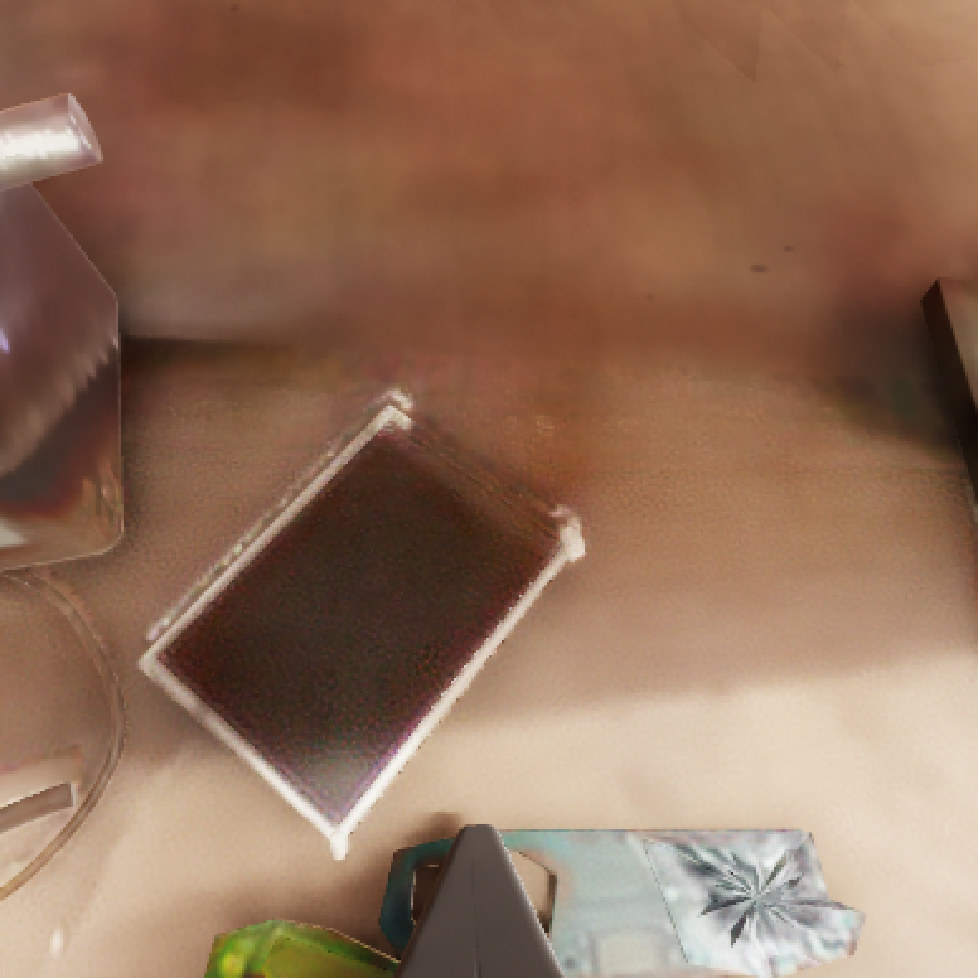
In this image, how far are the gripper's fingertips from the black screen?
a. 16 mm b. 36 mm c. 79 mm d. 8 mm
b. 36 mm
